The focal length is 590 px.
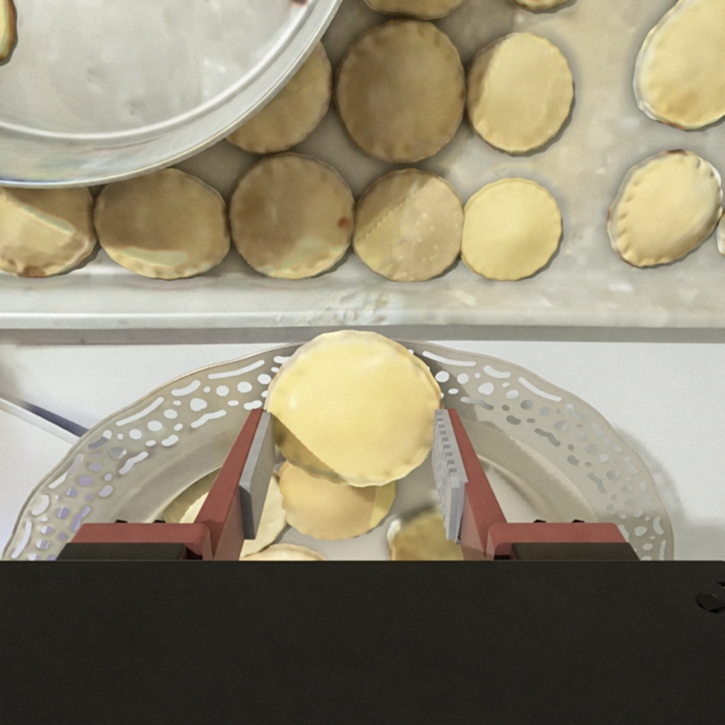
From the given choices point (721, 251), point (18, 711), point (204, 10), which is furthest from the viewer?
point (721, 251)

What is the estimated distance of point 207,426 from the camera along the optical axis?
211 mm

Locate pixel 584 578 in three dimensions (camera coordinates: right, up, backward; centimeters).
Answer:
(3.8, -3.7, -10.2)

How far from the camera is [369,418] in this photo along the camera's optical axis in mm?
181

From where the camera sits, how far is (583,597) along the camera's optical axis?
9.8cm

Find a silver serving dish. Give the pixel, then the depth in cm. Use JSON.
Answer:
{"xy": [552, 493], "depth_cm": 23.9}

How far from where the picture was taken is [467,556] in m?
0.146

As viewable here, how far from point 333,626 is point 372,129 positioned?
22.0 centimetres

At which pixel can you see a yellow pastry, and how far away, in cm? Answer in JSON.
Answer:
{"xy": [369, 407], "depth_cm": 18.0}

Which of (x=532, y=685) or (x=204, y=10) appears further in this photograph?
(x=204, y=10)

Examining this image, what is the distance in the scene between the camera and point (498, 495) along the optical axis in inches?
10.31

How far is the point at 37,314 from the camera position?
0.865 feet

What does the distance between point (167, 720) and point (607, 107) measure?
0.287 m

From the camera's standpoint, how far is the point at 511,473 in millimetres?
236

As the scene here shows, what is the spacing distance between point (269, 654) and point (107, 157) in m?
0.195

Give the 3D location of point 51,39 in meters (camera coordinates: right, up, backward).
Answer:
(-0.119, 0.123, -0.226)

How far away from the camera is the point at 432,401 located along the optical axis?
18.5cm

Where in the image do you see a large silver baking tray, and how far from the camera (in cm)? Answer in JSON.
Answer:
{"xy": [604, 83], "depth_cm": 26.5}

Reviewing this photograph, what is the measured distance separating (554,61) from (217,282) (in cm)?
17.9

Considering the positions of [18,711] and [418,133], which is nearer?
[18,711]
